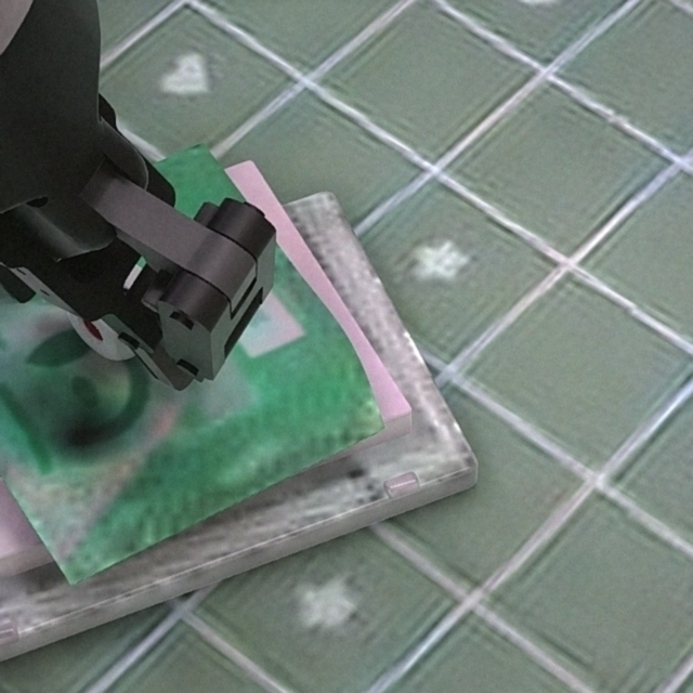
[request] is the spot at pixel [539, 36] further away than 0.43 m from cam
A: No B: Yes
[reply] B: Yes
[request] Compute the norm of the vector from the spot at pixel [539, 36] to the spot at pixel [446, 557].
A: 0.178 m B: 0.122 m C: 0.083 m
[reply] A: 0.178 m
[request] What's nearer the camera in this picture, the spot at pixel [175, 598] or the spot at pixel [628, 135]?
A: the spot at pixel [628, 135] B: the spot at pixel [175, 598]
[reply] B: the spot at pixel [175, 598]
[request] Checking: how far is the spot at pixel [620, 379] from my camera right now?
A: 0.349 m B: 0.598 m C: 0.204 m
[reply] B: 0.598 m
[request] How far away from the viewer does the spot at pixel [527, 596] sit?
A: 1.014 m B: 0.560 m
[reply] B: 0.560 m
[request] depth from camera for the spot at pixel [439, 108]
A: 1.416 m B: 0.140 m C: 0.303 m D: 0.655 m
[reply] D: 0.655 m
